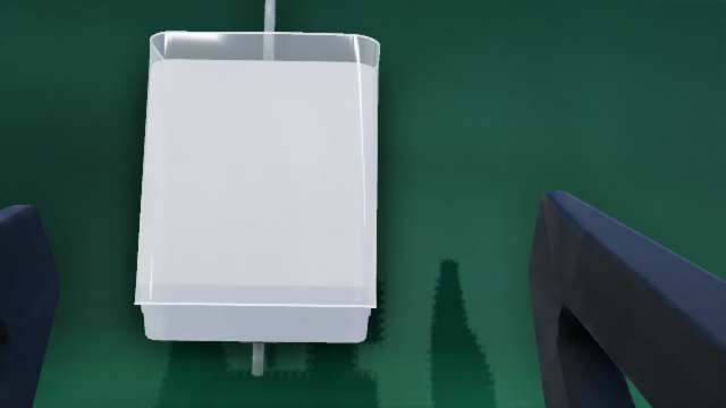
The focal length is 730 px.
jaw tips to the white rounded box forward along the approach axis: 2.9 centimetres
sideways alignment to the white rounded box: Left: 1.0 centimetres
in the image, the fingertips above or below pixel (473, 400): Above
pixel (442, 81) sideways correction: Right: 2.6 centimetres
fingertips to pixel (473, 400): 6.1 centimetres
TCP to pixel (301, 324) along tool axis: 1.2 centimetres
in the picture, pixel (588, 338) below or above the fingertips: Below
